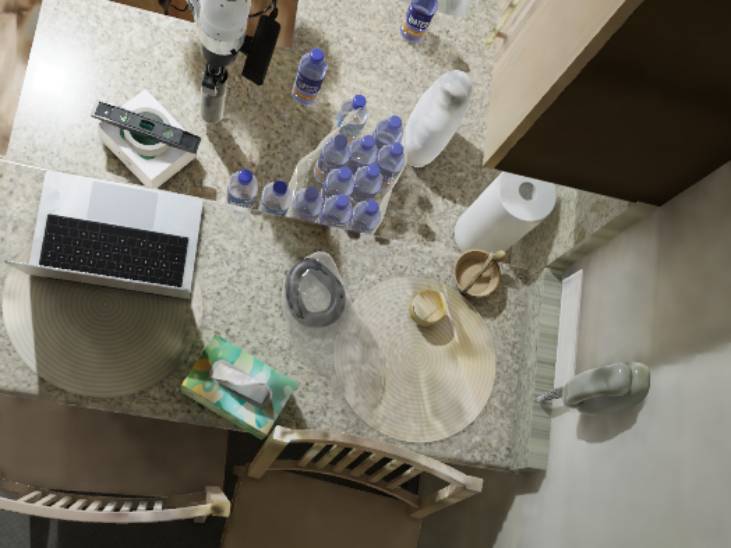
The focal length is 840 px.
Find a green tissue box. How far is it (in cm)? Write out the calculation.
Pixel: (212, 395)
Edges: (196, 361), (280, 412)
Size in the image = sqrt((280 - 196)^2 + (412 - 361)^2) = 98 px
Physical size: about 18.8 cm
Distance = focal length * physical size / size in the image = 840 * 18.8 / 98 = 161.1 cm
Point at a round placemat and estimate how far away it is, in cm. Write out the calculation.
Pixel: (91, 331)
Edges: (7, 330), (196, 336)
Size in the image = sqrt((196 - 7)^2 + (336 - 330)^2) = 189 px
Physical size: about 35.9 cm
Distance = focal length * physical size / size in the image = 840 * 35.9 / 189 = 159.6 cm
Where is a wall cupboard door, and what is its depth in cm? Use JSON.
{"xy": [540, 60], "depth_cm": 123.8}
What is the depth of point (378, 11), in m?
2.10
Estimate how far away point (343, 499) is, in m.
2.05
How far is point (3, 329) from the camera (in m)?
1.63
